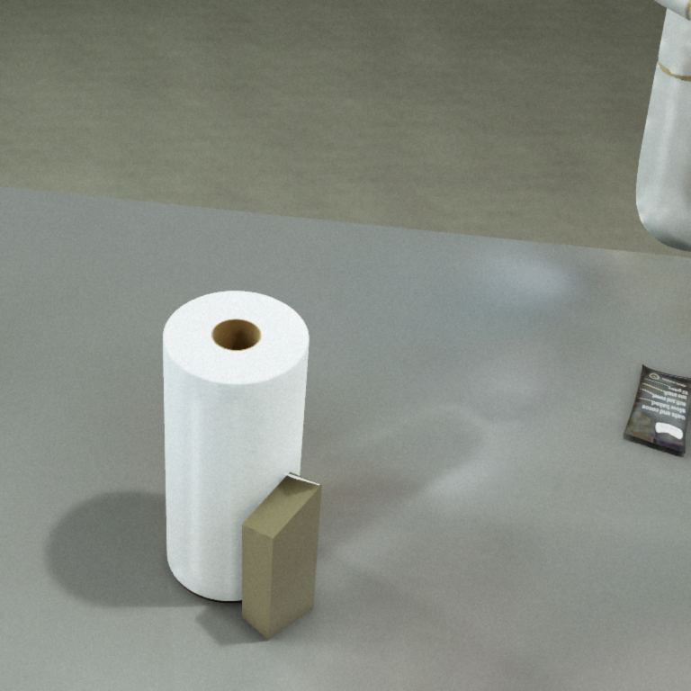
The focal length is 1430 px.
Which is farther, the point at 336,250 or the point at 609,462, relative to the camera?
the point at 336,250

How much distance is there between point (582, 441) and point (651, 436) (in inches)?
2.88

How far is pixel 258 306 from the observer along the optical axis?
3.985 feet

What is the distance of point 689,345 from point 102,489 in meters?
0.692

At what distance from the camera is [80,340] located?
159.2 centimetres

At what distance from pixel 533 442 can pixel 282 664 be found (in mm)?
391

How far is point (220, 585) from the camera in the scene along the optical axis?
1.302 meters

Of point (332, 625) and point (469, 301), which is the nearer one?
point (332, 625)

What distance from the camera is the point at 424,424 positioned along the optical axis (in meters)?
1.518

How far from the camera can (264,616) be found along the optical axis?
4.188 ft

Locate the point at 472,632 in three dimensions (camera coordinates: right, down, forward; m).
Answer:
(0.117, 0.264, 1.310)

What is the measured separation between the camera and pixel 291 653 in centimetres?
128.1

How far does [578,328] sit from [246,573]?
1.887 feet

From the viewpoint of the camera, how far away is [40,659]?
1262 mm

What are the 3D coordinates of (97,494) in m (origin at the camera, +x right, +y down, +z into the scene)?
(-0.246, 0.148, 1.416)

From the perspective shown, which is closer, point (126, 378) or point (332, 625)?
point (332, 625)

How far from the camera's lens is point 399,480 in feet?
4.768

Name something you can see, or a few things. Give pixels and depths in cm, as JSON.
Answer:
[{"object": "snack bar", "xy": [659, 389], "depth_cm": 155.9}]
